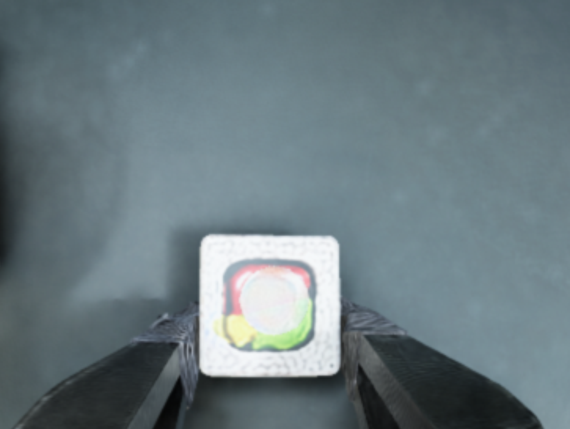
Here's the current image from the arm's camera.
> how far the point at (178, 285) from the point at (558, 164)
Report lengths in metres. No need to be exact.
0.15 meters
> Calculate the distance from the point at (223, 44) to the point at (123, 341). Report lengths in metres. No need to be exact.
0.11 meters
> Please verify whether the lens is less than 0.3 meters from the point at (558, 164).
Yep
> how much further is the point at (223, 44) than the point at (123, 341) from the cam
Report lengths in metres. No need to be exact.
0.03 meters
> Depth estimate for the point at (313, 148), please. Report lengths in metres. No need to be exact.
0.17 meters
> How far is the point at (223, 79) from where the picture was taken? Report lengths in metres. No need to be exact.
0.18 meters
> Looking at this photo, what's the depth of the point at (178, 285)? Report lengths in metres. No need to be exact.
0.16 meters
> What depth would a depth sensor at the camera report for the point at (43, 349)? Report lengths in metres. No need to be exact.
0.15 meters
